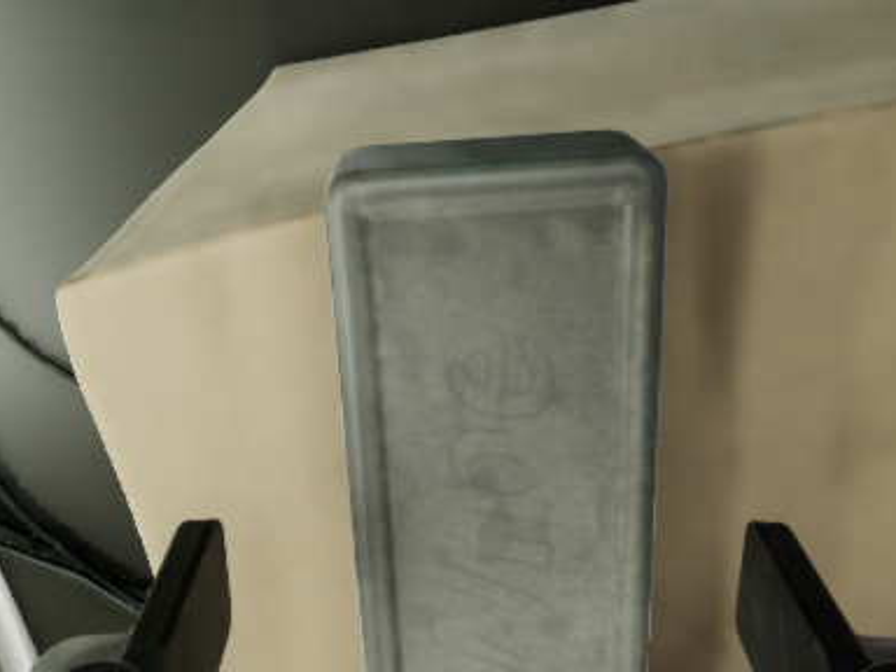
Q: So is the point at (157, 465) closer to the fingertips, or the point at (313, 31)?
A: the point at (157, 465)
